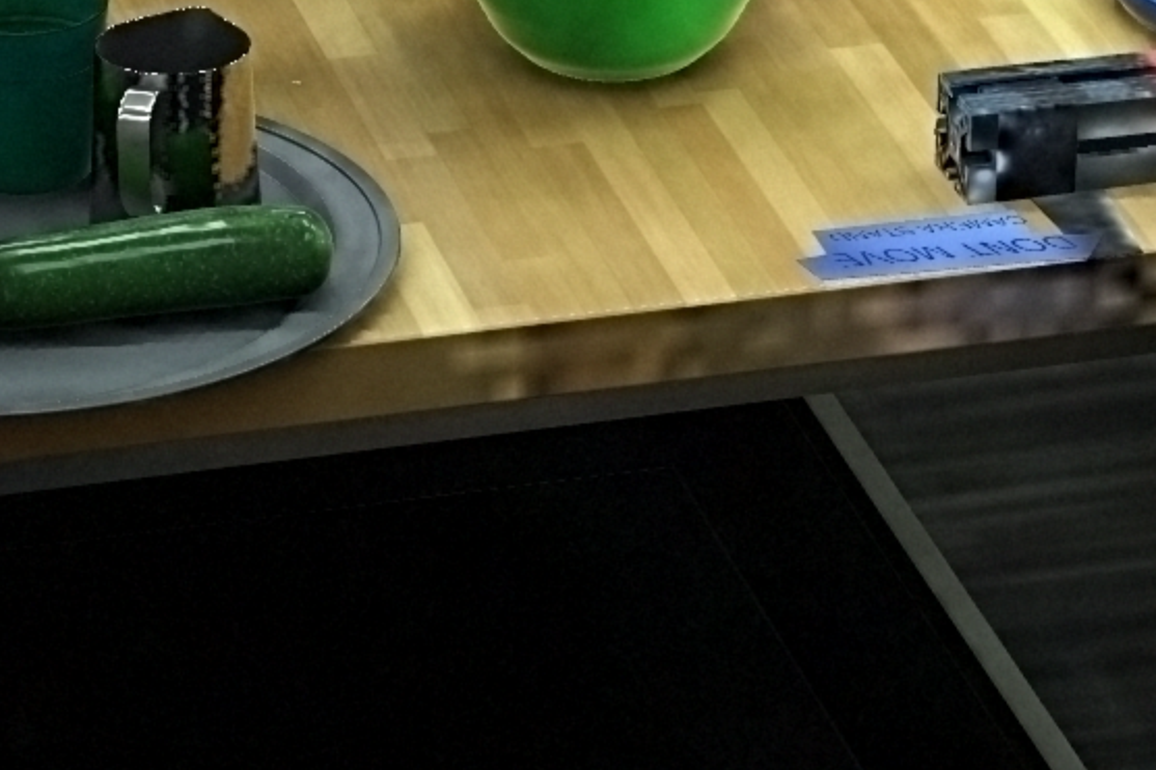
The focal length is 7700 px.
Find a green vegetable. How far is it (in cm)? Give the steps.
Position in the image: (32, 270)
Edge pixels: (109, 222), (120, 317)
Apparent size = sqrt((120 - 109)^2 + (317 - 222)^2) = 96 px
Real size: about 4.0 cm
Depth = focal length * real size / apparent size = 7700 * 4.0 / 96 = 320.8 cm
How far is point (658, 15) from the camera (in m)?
3.446
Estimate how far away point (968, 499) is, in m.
4.685
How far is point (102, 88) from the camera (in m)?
3.292
